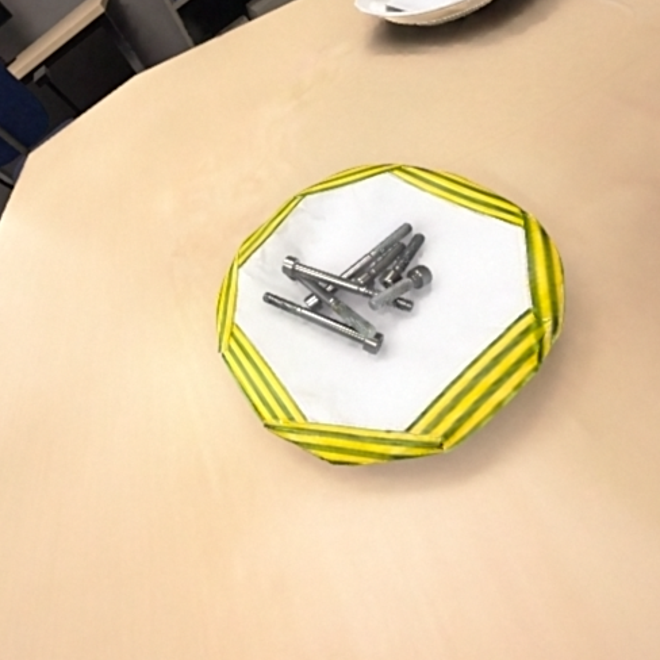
* **the short grey bolt at (382, 299) distance from viewpoint:** 0.117 metres
* **farther target (point (173, 363), point (403, 597)):** point (173, 363)
* **the long grey bolt at (295, 268)/point (373, 521) farther from lens:** the long grey bolt at (295, 268)
* **viewer distance to point (218, 158):** 0.239 metres
* **nearer item, point (269, 83) vs point (583, 65):** point (583, 65)
* **point (253, 160) z distance from camera:** 0.222 metres
